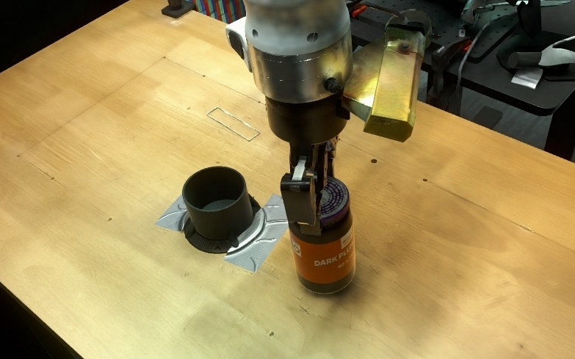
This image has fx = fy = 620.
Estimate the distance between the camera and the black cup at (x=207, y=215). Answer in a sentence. In camera coordinates, the black cup at (x=207, y=215) has a depth of 75.8 centimeters.
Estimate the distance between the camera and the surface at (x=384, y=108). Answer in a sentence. In camera coordinates, the surface at (x=384, y=108) has a depth of 49.4 centimeters.
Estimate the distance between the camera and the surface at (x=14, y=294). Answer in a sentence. In camera coordinates, the surface at (x=14, y=294) has a depth of 77.9 centimeters.
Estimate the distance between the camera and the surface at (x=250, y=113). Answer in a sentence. In camera coordinates, the surface at (x=250, y=113) has a depth of 98.2 centimeters.
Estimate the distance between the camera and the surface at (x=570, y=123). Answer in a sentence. In camera coordinates, the surface at (x=570, y=123) has a depth of 143.4 centimeters.
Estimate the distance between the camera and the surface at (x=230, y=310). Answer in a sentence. In camera coordinates, the surface at (x=230, y=310) has a depth of 73.0 centimeters.
